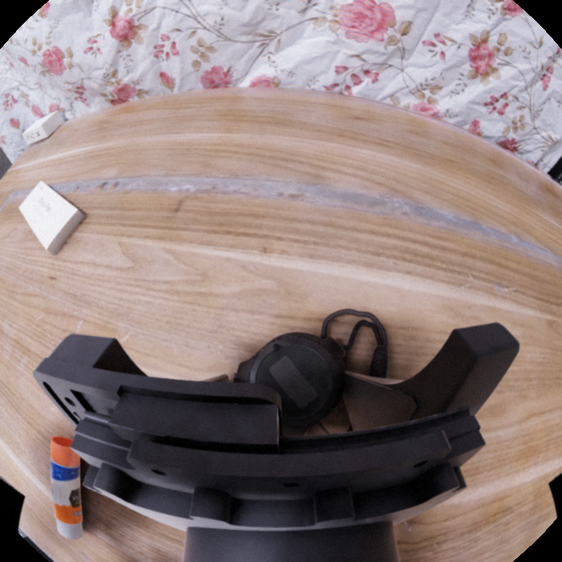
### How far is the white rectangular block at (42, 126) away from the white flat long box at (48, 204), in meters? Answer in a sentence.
My estimate is 0.417 m.

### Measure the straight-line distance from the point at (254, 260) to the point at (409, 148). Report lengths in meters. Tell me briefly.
Somewhere around 0.256 m.

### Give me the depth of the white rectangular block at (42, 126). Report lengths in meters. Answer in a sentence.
The depth is 0.335 m.

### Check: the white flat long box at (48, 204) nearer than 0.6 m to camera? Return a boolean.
true

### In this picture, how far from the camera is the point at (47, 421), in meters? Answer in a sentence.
The point at (47, 421) sits about 0.133 m away.

